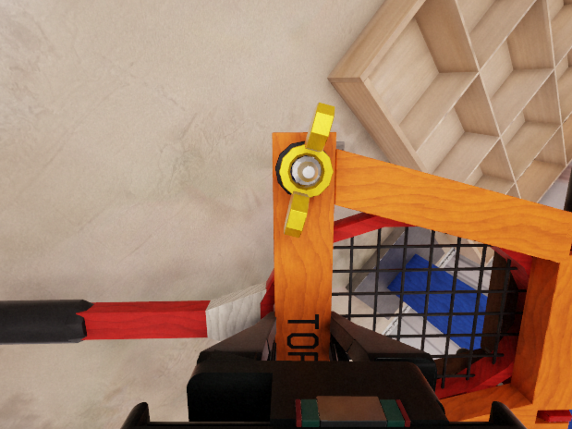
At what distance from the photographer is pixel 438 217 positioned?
0.454 feet

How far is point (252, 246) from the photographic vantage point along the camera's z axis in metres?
0.313

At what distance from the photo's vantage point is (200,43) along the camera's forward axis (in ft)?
0.713

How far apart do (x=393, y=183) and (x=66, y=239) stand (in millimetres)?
252

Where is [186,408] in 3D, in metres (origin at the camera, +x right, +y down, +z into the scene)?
(-0.131, 0.255, 0.365)

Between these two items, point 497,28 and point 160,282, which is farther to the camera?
point 497,28

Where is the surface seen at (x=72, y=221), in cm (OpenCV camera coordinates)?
(-17.2, 0.6, 22.4)

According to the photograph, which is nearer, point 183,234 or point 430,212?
point 430,212

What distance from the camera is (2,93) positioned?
0.179m

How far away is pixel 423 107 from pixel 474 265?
0.353 metres

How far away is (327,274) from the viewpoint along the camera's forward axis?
0.143 m

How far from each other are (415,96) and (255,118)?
0.203m

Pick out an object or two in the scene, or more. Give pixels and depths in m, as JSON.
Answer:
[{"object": "bolt", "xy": [311, 172], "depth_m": 0.106}, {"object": "wing nut", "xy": [318, 128], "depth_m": 0.097}]

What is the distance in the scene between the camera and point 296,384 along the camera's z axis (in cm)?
7.6

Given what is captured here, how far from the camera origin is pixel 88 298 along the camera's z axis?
0.253 meters

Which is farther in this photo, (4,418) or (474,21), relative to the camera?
(474,21)

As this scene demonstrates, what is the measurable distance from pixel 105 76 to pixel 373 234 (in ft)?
1.145

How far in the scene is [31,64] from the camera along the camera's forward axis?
180 millimetres
